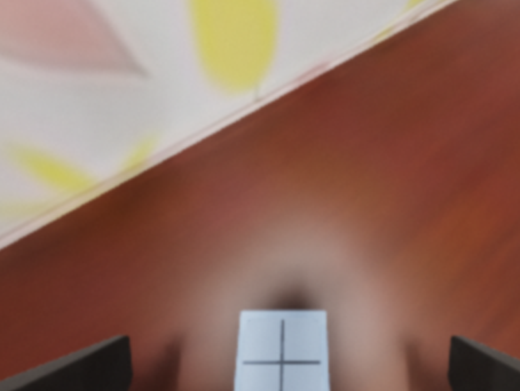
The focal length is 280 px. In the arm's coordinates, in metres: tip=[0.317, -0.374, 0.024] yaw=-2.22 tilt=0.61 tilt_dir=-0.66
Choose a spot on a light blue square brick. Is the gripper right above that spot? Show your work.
Light blue square brick: at (283, 351)
Where the gripper would land: (291, 350)
Offset right in the image ≈ -0.003 m
Offset up in the image ≈ 0.000 m
Image right, in the arm's axes = (cos(yaw), sin(yaw)) = (cos(-2.22), sin(-2.22)) = (-0.605, -0.797)
Image up, in the arm's axes = (-sin(yaw), cos(yaw)) = (0.797, -0.605)
Move = offset right · image right + offset up · image up = -0.003 · (-0.605, -0.797) + 0.000 · (0.797, -0.605) = (0.002, 0.002) m
New position = tip + move = (0.317, -0.374) + (0.002, 0.002) = (0.319, -0.372) m
Distance to move = √(0.002² + 0.002²) = 0.003 m
Lined up (within 0.02 m)? 0.003 < 0.02, so yes
